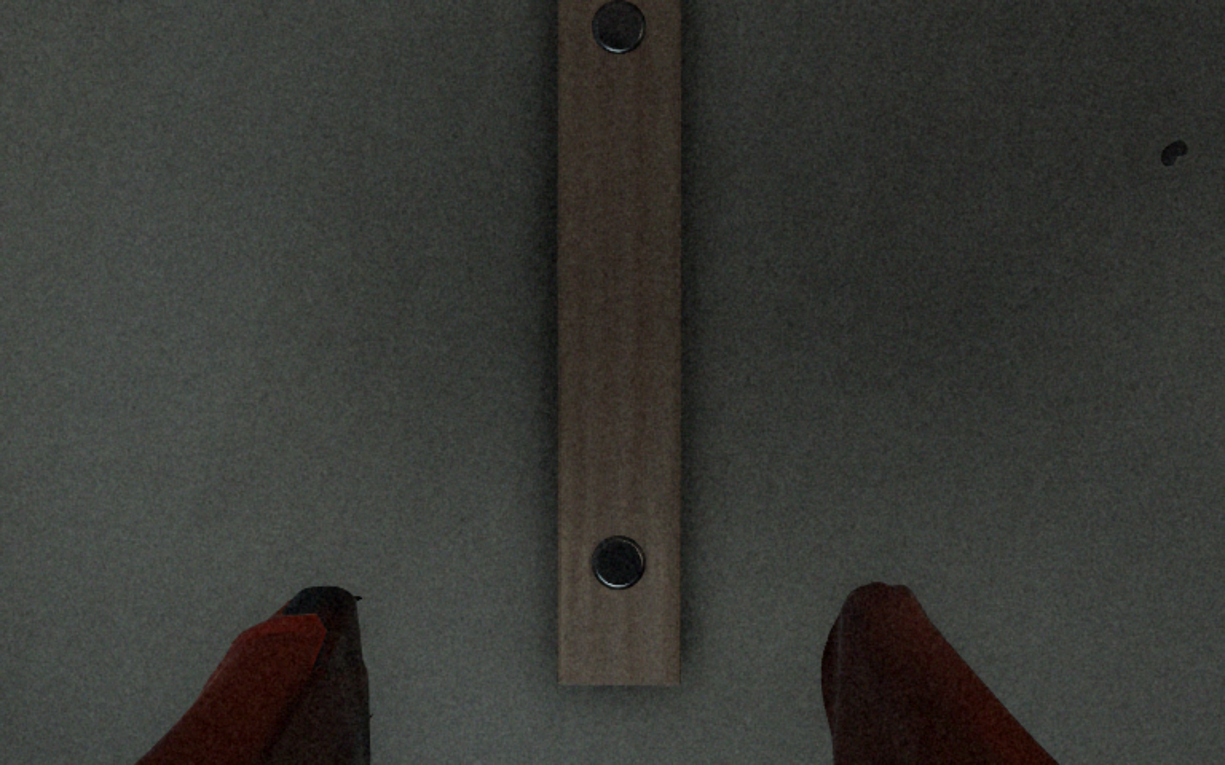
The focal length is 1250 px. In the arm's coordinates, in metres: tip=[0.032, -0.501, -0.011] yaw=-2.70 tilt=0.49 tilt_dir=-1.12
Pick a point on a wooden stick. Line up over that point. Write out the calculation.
Wooden stick: pixel (635, 372)
Where the gripper would land: (605, 587)
Error right in the image ≈ 0.004 m
Error up in the image ≈ 0.029 m
Image right, in the arm's axes = (cos(yaw), sin(yaw)) = (cos(-2.70), sin(-2.70)) = (-0.904, -0.427)
Image up, in the arm's axes = (-sin(yaw), cos(yaw)) = (0.427, -0.904)
Move = error right × image right + error up × image up = 0.004 × (-0.904, -0.427) + 0.029 × (0.427, -0.904) = (0.009, -0.028) m
New position = tip + move = (0.032, -0.501) + (0.009, -0.028) = (0.041, -0.529) m
Length of the move = √(0.009² + (-0.028)²) = 0.029 m
Lined up to begin with (within 0.02 m)? 0.029 ≥ 0.02, so no
